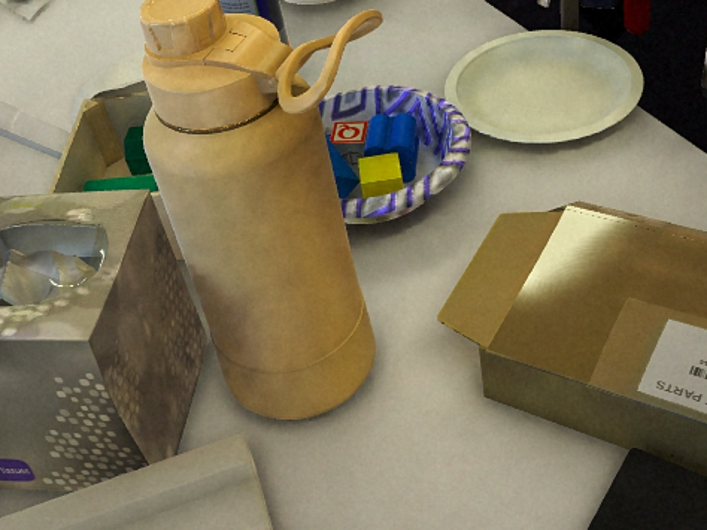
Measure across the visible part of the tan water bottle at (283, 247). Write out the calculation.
Actual size ≈ 8.9 cm
Edges: (188, 271), (347, 232)
Size in the image = √((347 − 188)² + (271 − 232)²) = 164 px
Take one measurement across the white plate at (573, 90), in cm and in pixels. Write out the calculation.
Actual size ≈ 15.0 cm
Edges: (444, 86), (642, 86)
Size in the image = 642 − 444 = 198 px
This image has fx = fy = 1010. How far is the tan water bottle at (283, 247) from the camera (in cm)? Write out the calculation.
Distance = focal length × actual size / size in the image = 1010 × 8.9 / 164 = 54.8 cm
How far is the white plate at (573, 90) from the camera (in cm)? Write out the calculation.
Distance = focal length × actual size / size in the image = 1010 × 15.0 / 198 = 76.5 cm
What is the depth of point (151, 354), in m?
0.572
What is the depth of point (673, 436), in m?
0.515
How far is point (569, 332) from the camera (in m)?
0.554
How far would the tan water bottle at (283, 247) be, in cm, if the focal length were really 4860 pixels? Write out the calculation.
Distance = focal length × actual size / size in the image = 4860 × 8.9 / 164 = 263.7 cm
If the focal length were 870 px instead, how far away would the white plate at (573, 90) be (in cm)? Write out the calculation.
Distance = focal length × actual size / size in the image = 870 × 15.0 / 198 = 65.9 cm
